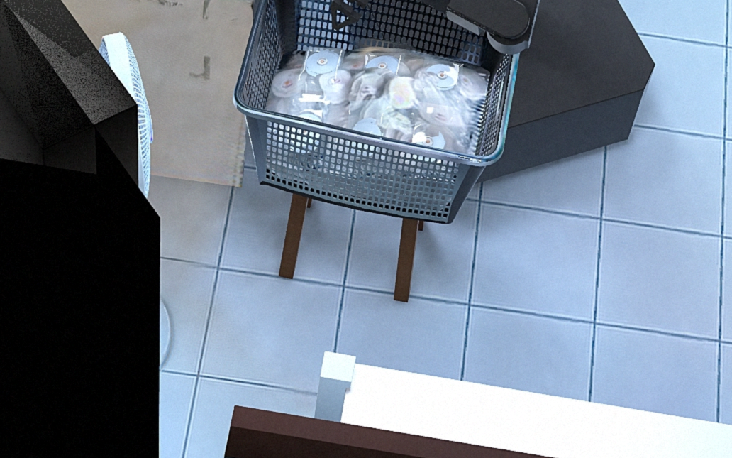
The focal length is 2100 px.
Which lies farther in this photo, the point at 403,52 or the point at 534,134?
the point at 534,134

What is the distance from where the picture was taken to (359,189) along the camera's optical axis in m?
4.602

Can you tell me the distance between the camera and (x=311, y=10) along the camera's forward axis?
466.2 cm

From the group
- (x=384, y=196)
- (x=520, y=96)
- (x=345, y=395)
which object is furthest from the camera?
(x=520, y=96)

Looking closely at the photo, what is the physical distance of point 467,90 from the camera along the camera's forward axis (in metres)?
4.623

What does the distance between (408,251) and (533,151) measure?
498mm

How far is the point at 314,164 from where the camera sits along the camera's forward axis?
4.502m

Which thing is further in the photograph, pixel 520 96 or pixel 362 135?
pixel 520 96

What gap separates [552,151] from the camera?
16.975 feet

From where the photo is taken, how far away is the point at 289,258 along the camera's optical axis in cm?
494.3

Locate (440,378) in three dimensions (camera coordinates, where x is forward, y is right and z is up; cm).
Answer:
(296.0, 10.5, -21.1)

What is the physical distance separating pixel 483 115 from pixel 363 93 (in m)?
0.285

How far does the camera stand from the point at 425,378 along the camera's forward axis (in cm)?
295.9

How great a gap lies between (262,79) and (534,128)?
2.568 ft

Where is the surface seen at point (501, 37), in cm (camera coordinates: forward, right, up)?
(428.5, 27.7, 38.9)

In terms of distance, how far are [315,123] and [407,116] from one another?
11.22 inches

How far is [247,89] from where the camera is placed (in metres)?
4.420

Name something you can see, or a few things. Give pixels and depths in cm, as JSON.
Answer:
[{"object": "dark plastic basket", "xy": [500, 65], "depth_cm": 461.7}, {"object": "stool", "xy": [413, 225], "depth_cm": 474.6}]
